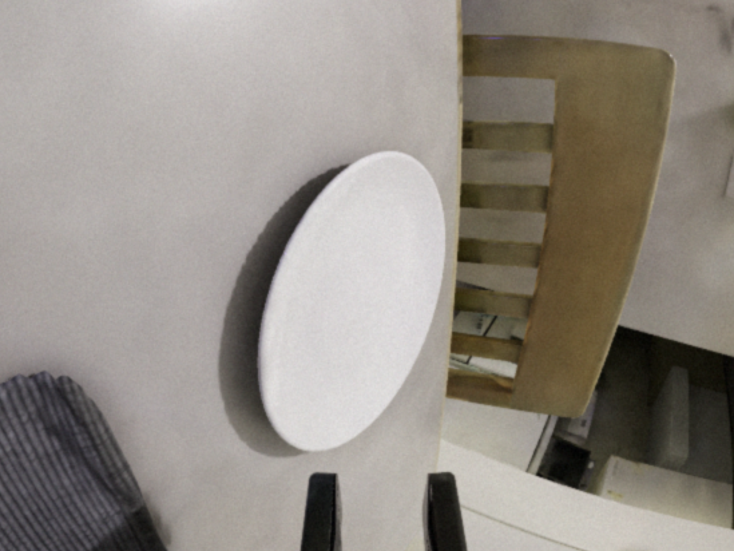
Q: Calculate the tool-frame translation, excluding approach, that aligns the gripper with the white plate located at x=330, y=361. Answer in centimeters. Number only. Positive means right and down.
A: (-2.2, +2.0)
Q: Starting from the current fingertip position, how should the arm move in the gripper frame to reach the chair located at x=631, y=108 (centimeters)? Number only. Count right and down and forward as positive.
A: (+19.8, -9.0, +22.3)
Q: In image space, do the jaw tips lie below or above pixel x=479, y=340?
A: below
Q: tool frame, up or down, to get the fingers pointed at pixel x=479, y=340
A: down
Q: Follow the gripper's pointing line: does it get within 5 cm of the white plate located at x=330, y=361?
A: yes
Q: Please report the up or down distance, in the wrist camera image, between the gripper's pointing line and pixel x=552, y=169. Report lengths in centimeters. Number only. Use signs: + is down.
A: -2.8
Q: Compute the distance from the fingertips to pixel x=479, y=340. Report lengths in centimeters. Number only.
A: 37.0
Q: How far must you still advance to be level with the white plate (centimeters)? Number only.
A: 7.9
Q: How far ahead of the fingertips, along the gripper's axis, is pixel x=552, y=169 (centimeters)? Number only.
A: 25.9
